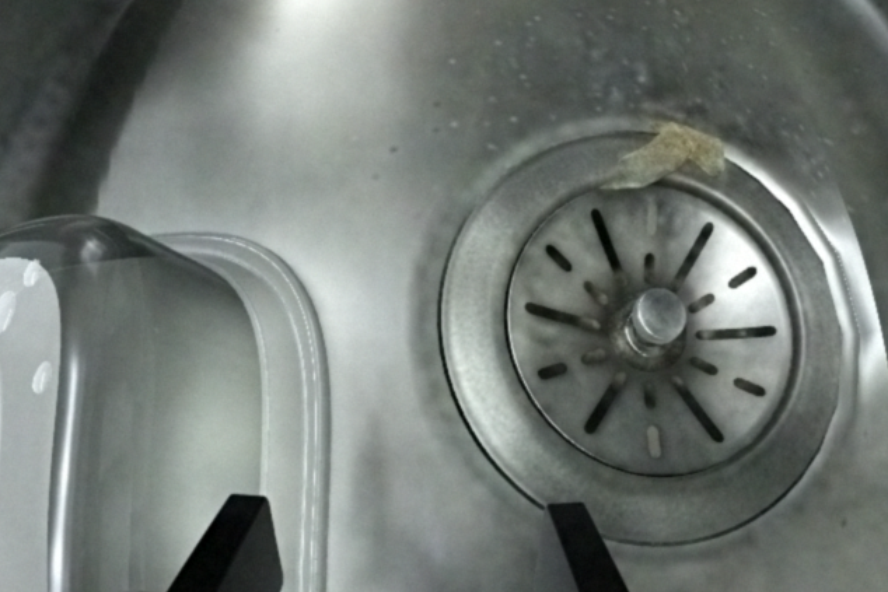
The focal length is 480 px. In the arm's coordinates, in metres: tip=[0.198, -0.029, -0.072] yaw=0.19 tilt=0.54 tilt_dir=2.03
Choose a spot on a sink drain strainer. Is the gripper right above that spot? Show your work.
Sink drain strainer: at (692, 322)
Where the gripper would land: (423, 529)
Error right in the picture ≈ 0.076 m
Error up in the picture ≈ 0.053 m
Picture right, in the arm's axes = (cos(yaw), sin(yaw)) = (cos(0.19), sin(0.19)) = (0.982, 0.189)
Picture up, in the arm's axes = (-sin(yaw), cos(yaw)) = (-0.189, 0.982)
Move = error right × picture right + error up × picture up = 0.076 × (0.982, 0.189) + 0.053 × (-0.189, 0.982) = (0.065, 0.066) m
New position = tip + move = (0.198, -0.029) + (0.065, 0.066) = (0.263, 0.037) m
Distance to move = √(0.065² + 0.066²) = 0.093 m
Lined up (within 0.02 m)? 0.093 ≥ 0.02, so no
